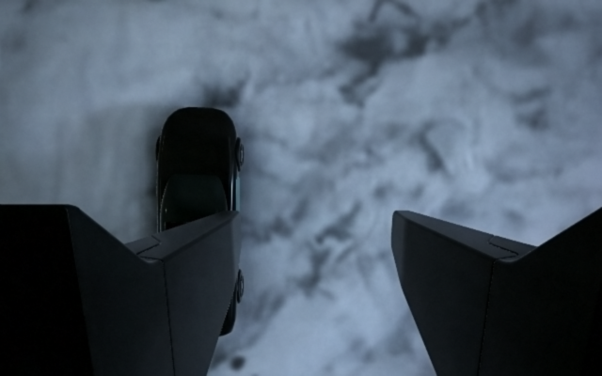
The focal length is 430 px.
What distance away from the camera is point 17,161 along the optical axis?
5.76 inches

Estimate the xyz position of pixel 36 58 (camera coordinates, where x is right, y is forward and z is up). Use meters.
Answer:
(-0.089, 0.145, 0.043)

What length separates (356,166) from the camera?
146 millimetres

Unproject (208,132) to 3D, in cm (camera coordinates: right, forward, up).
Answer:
(-2.9, 13.4, 1.7)

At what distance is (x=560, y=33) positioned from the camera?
0.471 feet

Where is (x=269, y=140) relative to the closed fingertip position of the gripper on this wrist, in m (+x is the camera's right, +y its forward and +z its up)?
(-0.015, 0.026, 0.028)

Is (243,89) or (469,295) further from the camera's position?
(243,89)

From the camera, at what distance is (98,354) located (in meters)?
0.050

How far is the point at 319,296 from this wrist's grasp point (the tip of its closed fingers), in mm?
39

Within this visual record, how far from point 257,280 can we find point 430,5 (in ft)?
0.358

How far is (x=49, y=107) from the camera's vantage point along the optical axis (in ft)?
0.477

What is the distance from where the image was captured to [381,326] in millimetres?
149

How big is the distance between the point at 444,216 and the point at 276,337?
0.233ft

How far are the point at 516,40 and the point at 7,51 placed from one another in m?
0.170

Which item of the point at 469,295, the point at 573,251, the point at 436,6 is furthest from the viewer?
the point at 436,6

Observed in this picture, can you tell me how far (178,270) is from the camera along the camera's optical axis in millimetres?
72

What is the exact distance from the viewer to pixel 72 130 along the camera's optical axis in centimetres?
14.6

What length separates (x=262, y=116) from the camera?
14.5 centimetres

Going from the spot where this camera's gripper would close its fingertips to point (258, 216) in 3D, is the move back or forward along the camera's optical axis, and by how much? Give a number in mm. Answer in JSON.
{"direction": "forward", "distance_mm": 28}

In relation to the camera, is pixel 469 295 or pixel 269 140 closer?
pixel 469 295

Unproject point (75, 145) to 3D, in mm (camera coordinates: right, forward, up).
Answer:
(-76, 146, 14)

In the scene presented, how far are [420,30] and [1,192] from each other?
152 millimetres

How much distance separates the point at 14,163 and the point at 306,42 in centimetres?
10.7

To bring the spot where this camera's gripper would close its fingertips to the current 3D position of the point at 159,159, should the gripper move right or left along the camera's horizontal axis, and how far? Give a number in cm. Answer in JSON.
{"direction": "left", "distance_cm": 4.8}

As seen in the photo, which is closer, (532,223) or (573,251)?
(573,251)

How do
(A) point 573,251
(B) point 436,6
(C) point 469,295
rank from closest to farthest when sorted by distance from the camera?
(A) point 573,251, (C) point 469,295, (B) point 436,6

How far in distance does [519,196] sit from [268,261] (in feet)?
0.289
